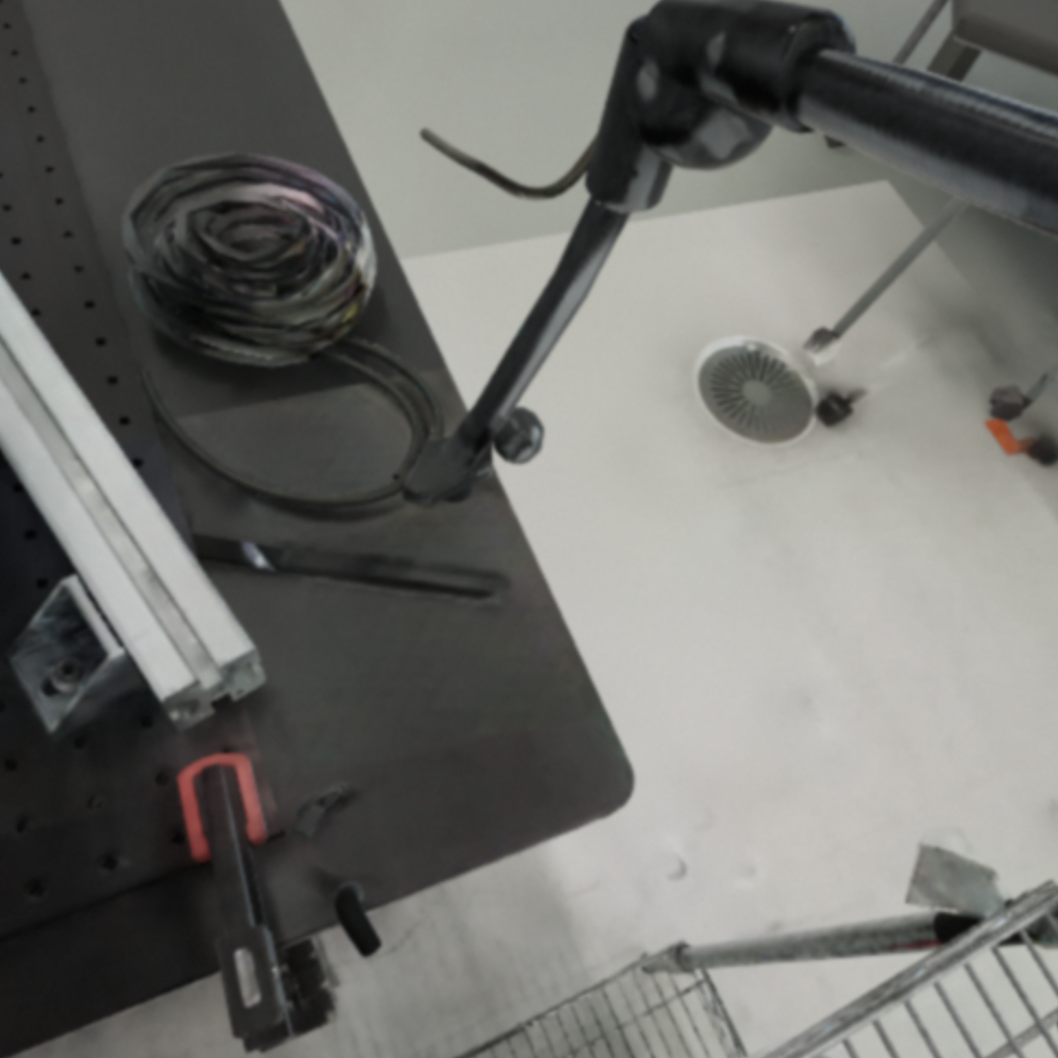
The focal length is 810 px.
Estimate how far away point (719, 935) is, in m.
1.103
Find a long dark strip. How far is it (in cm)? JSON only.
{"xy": [408, 577], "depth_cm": 39.6}
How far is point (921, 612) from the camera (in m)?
1.397
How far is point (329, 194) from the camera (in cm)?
44.8
